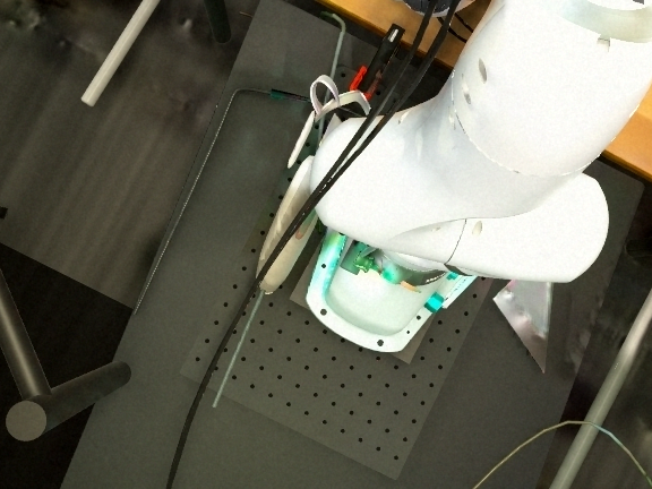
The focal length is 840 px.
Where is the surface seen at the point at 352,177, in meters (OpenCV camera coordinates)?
(0.021, -0.053, 0.662)

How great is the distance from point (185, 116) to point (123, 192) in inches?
8.37

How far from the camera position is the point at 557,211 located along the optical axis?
669 millimetres

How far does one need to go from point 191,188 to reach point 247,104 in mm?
130

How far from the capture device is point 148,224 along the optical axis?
5.997 ft

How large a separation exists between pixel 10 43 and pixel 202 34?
40.8cm

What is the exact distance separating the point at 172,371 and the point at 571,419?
1098 millimetres

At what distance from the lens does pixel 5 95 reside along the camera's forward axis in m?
1.828

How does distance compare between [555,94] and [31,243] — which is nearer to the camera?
[555,94]

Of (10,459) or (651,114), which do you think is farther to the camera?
(10,459)

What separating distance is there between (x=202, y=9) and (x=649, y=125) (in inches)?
42.57

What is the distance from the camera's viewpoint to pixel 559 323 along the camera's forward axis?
3.591ft

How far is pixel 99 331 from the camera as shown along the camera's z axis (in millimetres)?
1812

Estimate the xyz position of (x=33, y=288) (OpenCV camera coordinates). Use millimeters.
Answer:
(-622, 93, 1810)

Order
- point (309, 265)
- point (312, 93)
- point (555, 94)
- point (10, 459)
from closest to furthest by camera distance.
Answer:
point (555, 94) < point (312, 93) < point (309, 265) < point (10, 459)

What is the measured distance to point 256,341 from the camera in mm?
1062

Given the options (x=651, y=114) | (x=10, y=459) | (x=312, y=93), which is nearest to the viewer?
(x=312, y=93)

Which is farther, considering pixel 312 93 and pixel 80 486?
pixel 80 486

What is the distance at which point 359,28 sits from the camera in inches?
73.66

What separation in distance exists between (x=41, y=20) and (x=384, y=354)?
120.7 centimetres

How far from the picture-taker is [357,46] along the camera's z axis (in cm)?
110.1

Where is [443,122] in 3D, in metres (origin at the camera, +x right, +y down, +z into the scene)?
(0.077, -0.080, 0.553)

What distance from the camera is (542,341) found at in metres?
1.074
